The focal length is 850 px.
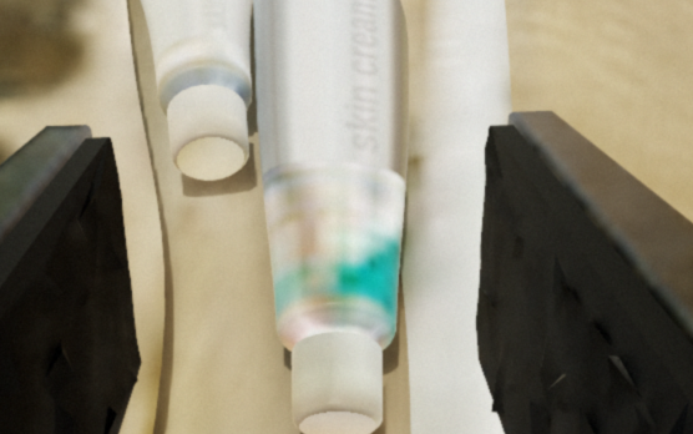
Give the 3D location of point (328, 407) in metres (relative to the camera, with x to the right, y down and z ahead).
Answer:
(-0.003, 0.027, 0.123)

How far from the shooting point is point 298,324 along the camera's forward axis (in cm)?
13.1

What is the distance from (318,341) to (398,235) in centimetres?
2.7

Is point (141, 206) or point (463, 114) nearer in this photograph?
point (141, 206)

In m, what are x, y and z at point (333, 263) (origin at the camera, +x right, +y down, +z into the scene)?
(-0.002, 0.007, 0.134)

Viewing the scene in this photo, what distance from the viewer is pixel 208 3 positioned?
17.4 centimetres

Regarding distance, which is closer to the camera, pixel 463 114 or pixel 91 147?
pixel 91 147

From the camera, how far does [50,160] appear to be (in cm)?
6.5

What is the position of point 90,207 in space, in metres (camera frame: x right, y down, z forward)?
(-0.019, -0.001, 0.064)

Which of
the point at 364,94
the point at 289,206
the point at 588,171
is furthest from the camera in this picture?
the point at 364,94

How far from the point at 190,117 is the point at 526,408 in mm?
105

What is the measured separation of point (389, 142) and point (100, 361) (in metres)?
0.100

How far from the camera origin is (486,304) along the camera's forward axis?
0.075 meters

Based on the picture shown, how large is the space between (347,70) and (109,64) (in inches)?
1.95

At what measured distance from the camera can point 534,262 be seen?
0.059 m

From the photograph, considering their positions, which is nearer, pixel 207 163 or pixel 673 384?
pixel 673 384

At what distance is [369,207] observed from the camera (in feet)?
0.475

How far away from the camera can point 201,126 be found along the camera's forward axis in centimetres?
15.3

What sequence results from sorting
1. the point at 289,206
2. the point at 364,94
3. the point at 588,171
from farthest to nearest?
1. the point at 364,94
2. the point at 289,206
3. the point at 588,171

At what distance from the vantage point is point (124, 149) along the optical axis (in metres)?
0.161

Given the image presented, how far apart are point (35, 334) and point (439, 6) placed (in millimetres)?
156

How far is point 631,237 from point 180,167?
0.119m

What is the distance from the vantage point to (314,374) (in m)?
0.126
